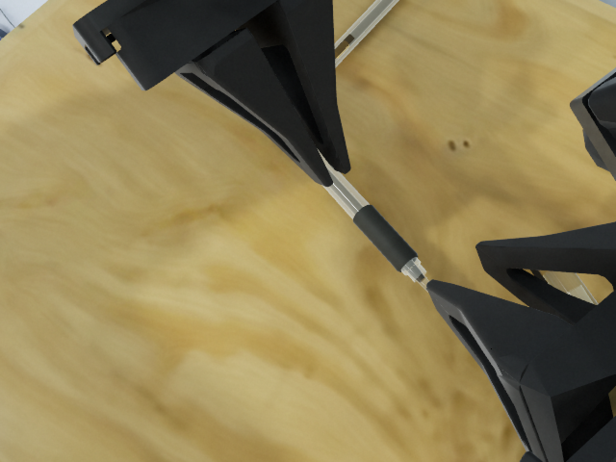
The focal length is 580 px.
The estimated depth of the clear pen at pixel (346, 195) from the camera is 10 inches.
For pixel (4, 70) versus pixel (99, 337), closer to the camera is pixel (99, 337).
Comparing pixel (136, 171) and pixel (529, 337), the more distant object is pixel (136, 171).
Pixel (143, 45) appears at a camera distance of 7 inches.
